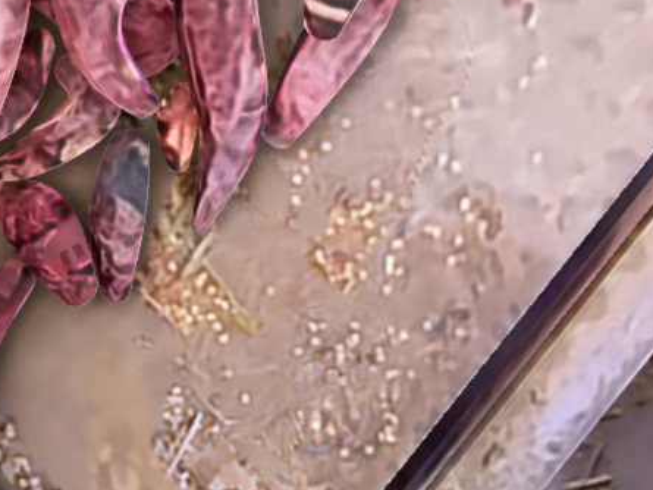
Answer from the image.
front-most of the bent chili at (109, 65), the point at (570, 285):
bent chili at (109, 65)
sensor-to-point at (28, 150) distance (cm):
34
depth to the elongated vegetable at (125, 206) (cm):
34
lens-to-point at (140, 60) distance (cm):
33
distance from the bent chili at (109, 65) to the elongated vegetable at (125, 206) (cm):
5
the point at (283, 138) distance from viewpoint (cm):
34
